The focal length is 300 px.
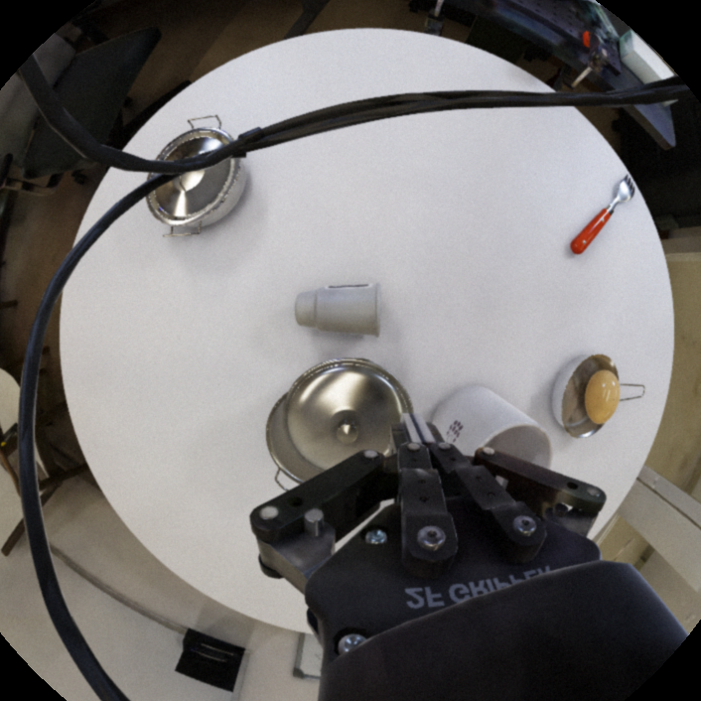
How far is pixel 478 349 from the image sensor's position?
0.278 metres

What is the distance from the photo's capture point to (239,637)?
70.0 centimetres

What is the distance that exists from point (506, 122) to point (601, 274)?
0.204m

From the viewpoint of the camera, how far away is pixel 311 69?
0.226 m

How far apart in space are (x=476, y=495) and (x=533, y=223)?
0.293 meters

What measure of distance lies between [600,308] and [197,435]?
19.09 inches

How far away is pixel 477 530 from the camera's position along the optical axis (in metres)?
0.070

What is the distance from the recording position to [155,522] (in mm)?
317

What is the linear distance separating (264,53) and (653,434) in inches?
30.10

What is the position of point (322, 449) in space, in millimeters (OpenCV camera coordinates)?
(-21, 72, 211)

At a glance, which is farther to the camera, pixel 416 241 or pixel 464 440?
pixel 416 241

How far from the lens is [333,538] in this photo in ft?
0.247

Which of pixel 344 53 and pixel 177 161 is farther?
pixel 344 53

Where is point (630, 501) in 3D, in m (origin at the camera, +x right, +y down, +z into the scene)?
(1.184, 0.619, 0.767)

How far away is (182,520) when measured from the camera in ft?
1.031

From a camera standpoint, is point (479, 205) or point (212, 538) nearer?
point (479, 205)

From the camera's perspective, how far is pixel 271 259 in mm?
263
